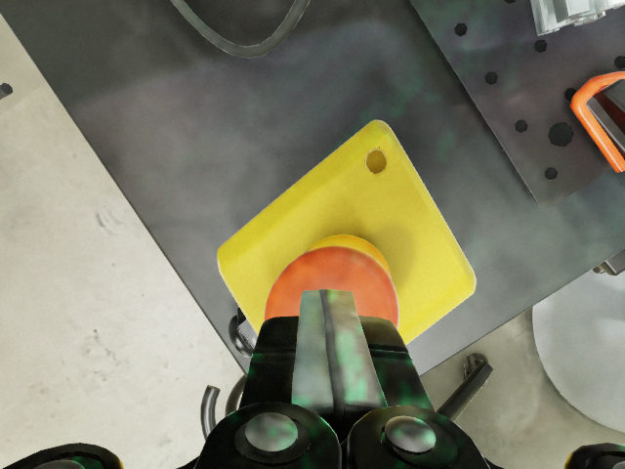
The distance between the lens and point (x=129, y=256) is 103 centimeters.
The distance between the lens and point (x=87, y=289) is 104 centimeters.
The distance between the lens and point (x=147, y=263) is 103 centimeters.
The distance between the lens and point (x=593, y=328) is 102 centimeters.
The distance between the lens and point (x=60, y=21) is 21 centimeters.
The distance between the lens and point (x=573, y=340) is 102 centimeters.
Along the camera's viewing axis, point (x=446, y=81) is 21 centimeters out.
